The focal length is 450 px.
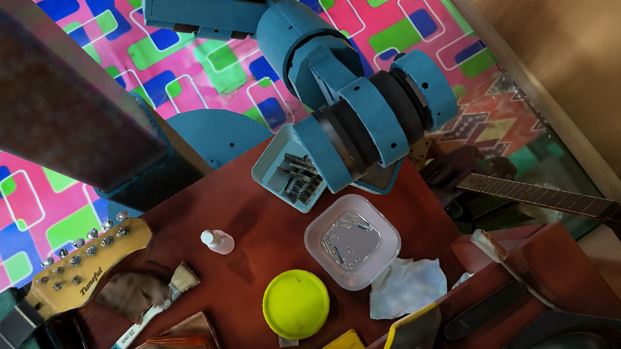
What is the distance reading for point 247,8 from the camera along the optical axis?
476 millimetres

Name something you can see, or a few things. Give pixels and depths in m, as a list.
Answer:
- brown rag [124,289]: 0.676 m
- electric guitar [47,288]: 0.625 m
- dark guitar [449,178]: 1.312 m
- translucent plastic tub [364,242]: 0.691 m

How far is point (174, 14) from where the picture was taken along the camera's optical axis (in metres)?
0.455

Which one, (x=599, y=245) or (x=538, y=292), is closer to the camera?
(x=538, y=292)

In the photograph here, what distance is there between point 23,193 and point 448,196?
56.51 inches

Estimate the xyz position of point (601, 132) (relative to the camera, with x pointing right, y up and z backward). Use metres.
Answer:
(0.951, 0.138, -1.462)

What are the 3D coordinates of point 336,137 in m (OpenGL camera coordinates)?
(0.017, 0.023, -0.285)

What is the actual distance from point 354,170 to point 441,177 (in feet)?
3.606

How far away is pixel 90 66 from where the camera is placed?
55.4 cm

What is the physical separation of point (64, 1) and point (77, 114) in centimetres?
153.5

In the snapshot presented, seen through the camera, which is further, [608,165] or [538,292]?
[608,165]

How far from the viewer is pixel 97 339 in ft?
2.193

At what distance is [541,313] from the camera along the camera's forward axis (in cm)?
40.9

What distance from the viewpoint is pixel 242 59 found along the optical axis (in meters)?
1.679

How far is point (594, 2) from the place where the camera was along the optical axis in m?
1.223

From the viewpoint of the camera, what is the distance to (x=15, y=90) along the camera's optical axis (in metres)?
0.422

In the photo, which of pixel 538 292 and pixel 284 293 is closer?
pixel 538 292

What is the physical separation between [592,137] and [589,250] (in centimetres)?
39.7
